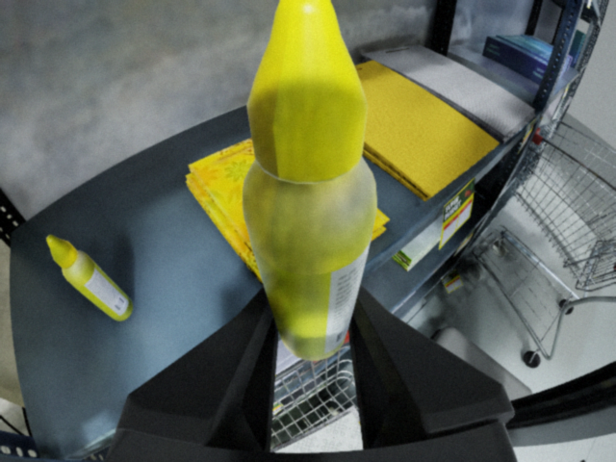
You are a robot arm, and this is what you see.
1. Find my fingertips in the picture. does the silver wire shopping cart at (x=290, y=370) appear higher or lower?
The silver wire shopping cart at (x=290, y=370) is lower in the picture.
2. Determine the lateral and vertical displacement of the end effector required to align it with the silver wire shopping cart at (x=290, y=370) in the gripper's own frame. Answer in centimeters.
Move 2.2 centimeters to the left and 23.1 centimeters down.
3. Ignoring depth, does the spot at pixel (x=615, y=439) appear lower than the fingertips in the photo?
Yes.
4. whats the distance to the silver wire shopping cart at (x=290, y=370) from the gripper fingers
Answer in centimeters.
About 25.6 centimeters straight-line.
